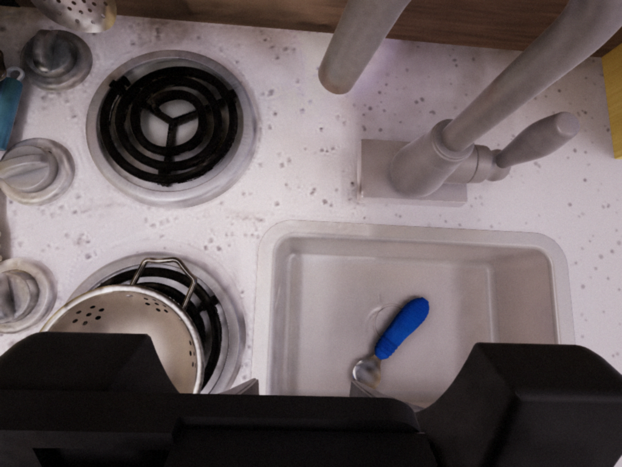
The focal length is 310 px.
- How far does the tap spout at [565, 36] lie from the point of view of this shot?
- 0.109 metres, roughly.
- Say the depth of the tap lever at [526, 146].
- Looks like 0.193 metres.
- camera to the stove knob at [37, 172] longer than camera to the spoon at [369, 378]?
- no
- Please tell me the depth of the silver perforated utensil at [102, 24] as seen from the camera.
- It's about 0.207 metres away.
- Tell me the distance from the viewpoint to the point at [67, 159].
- 0.246 metres.
